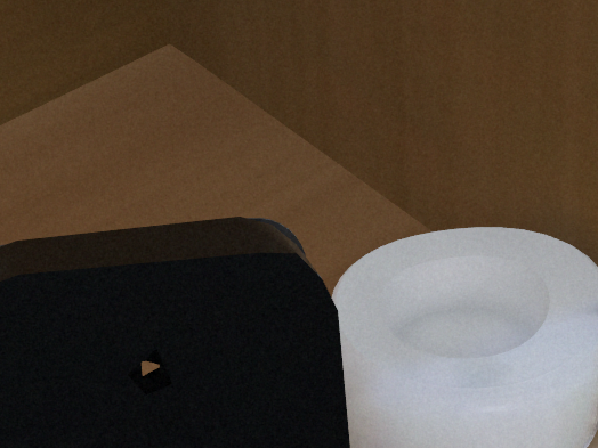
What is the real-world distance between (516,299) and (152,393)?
0.385 meters

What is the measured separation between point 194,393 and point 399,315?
377mm

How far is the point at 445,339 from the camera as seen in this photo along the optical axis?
2.286ft

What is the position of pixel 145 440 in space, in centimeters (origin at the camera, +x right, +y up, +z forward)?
(-1.9, -2.7, 32.6)

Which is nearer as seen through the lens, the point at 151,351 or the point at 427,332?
the point at 151,351

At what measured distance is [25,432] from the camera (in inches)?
12.75

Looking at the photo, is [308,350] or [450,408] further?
[450,408]

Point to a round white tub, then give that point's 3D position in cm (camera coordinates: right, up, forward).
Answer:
(458, 322), at (4.3, -2.6, 70.3)

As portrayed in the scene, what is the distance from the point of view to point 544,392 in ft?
2.168

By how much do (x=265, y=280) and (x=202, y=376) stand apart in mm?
14

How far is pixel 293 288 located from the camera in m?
0.325

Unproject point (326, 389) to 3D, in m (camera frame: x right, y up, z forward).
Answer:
(0.004, -0.021, 0.328)

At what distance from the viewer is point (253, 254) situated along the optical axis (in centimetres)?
32.4

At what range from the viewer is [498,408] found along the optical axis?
0.658 m

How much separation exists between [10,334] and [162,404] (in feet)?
0.068

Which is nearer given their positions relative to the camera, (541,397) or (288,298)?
(288,298)

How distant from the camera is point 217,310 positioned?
32.4 cm

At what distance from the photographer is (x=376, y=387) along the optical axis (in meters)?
0.666
